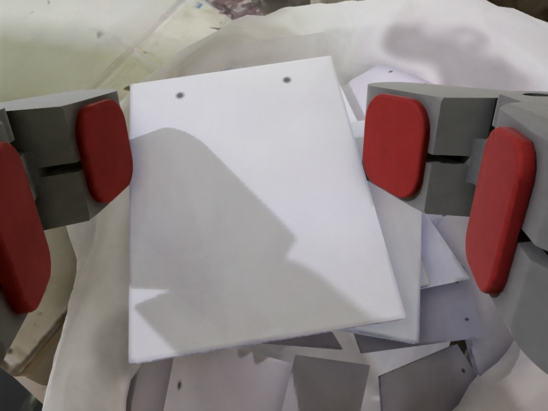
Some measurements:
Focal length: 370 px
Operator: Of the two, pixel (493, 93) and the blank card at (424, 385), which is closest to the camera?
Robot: pixel (493, 93)
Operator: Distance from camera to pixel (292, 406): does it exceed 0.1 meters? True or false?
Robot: true
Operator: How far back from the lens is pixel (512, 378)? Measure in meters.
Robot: 0.134 meters
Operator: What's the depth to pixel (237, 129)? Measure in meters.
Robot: 0.147 meters
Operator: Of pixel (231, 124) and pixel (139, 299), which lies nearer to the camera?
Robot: pixel (139, 299)
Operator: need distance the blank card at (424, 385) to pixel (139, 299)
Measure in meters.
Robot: 0.123 meters
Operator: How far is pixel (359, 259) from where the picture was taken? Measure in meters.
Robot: 0.125 meters
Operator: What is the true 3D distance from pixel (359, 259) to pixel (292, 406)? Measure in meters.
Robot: 0.072 meters
